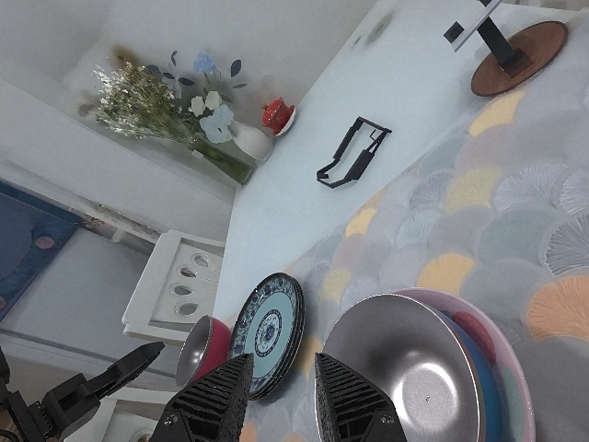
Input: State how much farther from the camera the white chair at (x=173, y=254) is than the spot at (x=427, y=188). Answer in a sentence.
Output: Depth difference is 59.3 cm.
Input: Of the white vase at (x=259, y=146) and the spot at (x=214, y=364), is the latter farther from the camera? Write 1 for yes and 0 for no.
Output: 0
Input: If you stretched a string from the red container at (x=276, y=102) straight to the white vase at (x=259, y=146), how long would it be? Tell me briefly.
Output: 15.2 cm or so.
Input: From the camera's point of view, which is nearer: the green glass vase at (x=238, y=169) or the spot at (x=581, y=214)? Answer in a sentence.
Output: The nearer one is the spot at (x=581, y=214).
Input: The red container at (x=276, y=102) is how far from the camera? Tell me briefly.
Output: Somewhere near 91.6 cm.
